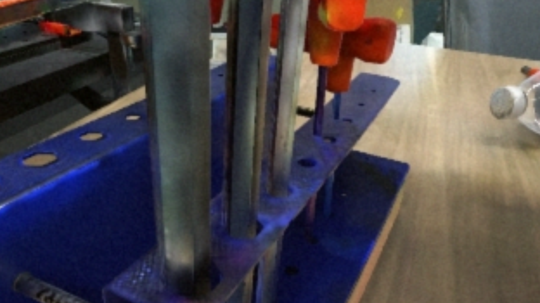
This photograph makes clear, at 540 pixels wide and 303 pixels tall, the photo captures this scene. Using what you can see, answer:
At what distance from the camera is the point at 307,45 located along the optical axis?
0.556 feet

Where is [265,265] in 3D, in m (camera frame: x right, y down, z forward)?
(-0.001, 0.036, 0.139)

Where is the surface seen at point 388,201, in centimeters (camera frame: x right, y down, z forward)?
(5.9, 2.5, 21.6)

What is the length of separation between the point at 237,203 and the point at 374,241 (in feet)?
0.336

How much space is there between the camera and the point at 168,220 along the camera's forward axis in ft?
0.265

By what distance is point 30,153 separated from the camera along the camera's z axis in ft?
0.466

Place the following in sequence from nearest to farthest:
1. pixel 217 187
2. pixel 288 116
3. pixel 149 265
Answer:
pixel 149 265 → pixel 288 116 → pixel 217 187

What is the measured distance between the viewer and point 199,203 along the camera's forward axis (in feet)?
0.266

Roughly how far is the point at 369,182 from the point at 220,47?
256 millimetres

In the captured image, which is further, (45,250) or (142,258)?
(45,250)

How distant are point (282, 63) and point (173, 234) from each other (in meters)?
0.051

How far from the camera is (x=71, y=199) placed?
13.6 cm

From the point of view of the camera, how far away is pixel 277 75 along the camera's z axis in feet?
0.370

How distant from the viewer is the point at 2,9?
15.20 inches

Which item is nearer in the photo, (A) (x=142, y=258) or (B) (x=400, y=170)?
(A) (x=142, y=258)

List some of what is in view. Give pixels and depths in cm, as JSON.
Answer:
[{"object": "short hex key", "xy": [336, 11], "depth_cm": 12.9}]

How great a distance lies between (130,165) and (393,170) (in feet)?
0.485

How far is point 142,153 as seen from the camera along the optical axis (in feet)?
0.529
